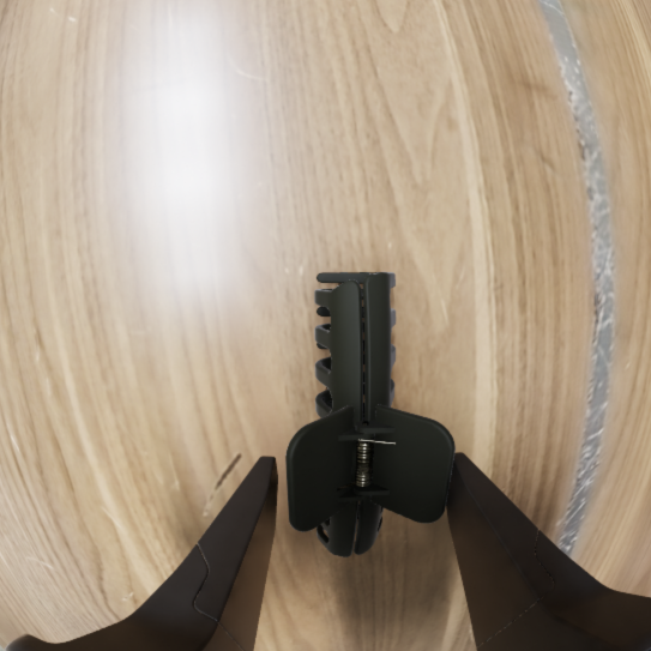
**Question:** Need the camera-distance difference: the black hair clip at (x=339, y=470) minus the surface at (x=507, y=546).
**Answer:** approx. 1.6 inches

**Question:** Need the camera-distance difference: the surface at (x=208, y=380) minus the surface at (x=508, y=596).
**Answer:** approx. 3.1 inches

**Question:** Need the camera-distance difference: the surface at (x=247, y=448) minus the surface at (x=373, y=325).
**Answer:** approx. 1.4 inches

**Question:** Length of the straight line joining the black hair clip at (x=339, y=470) and the surface at (x=507, y=546)?
**Answer:** approx. 2.1 inches

**Question:** Find the distance between the surface at (x=82, y=307) and the camera.
**Answer:** approx. 4.9 inches

**Question:** distance camera the surface at (x=302, y=229)
**Answer:** approx. 5.2 inches

**Question:** What's the 3D distance the surface at (x=82, y=307) to the surface at (x=373, y=325)?
**Answer:** approx. 4.4 inches

